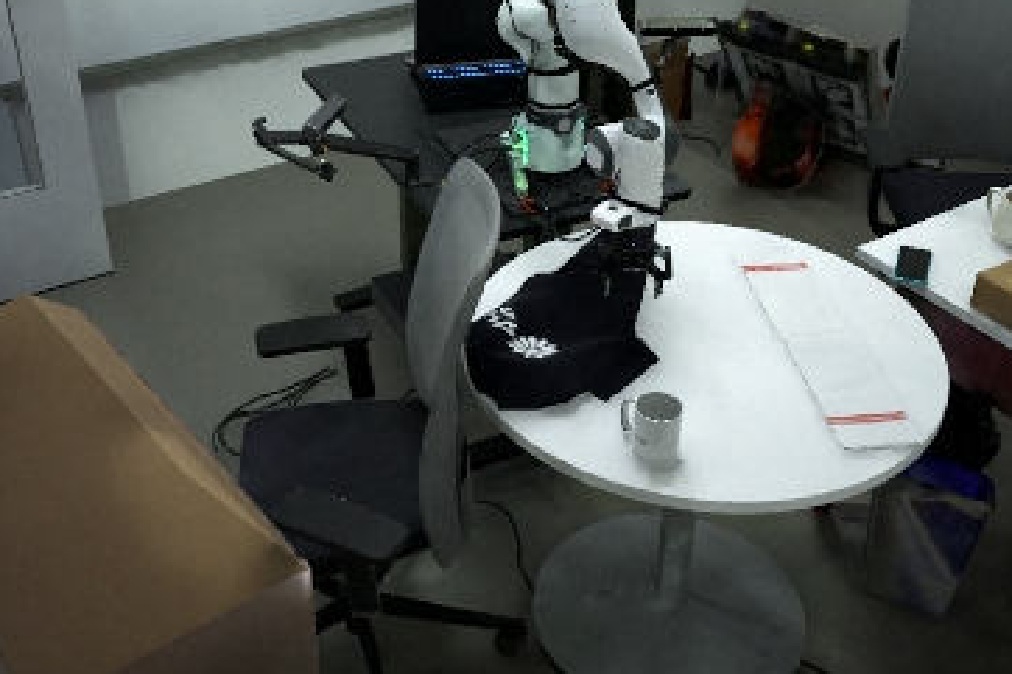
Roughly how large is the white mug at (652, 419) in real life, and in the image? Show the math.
Actual span ≈ 12.3 cm
Endpoints: (652, 392), (652, 466)
Span in the image = 466 - 392 = 74 px
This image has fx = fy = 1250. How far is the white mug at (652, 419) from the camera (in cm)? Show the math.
Distance = focal length · actual span / span in the image = 1250 · 12.3 / 74 = 207.8 cm
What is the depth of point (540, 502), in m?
3.088
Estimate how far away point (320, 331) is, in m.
2.584
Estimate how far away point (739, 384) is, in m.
2.276
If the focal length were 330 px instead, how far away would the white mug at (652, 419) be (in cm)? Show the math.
Distance = focal length · actual span / span in the image = 330 · 12.3 / 74 = 54.9 cm
